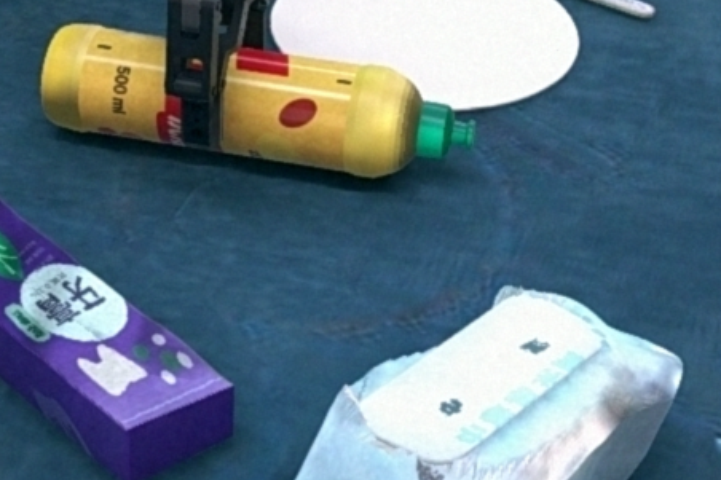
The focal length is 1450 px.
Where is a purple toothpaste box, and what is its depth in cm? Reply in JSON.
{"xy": [147, 391], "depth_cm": 62.8}
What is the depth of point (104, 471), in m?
0.64
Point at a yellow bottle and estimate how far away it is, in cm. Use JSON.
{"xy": [338, 112], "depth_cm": 79.3}
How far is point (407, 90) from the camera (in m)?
0.80
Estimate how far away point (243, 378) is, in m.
0.69
